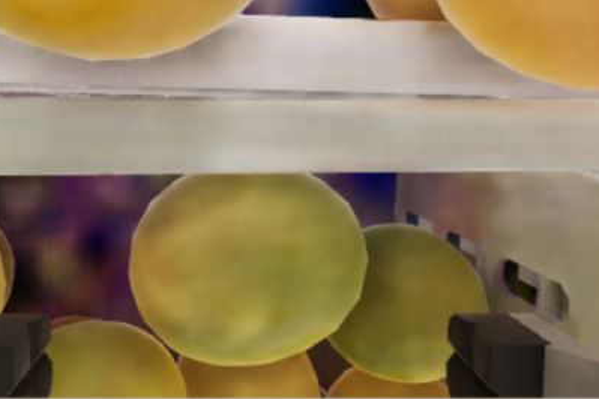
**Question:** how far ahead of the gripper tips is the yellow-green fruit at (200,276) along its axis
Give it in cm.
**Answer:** 2.3

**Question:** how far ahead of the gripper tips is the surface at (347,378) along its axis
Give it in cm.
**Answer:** 9.8

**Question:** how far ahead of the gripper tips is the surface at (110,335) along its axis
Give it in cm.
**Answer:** 5.4

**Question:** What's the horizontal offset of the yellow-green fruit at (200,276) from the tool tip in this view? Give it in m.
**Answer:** left: 0.011

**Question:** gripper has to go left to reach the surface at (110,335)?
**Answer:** Yes

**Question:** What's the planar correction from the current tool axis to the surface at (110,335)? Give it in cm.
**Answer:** left: 4.0 / down: 2.0

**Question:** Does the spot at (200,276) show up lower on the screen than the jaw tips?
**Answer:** No

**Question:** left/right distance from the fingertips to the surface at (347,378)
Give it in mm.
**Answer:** right: 41

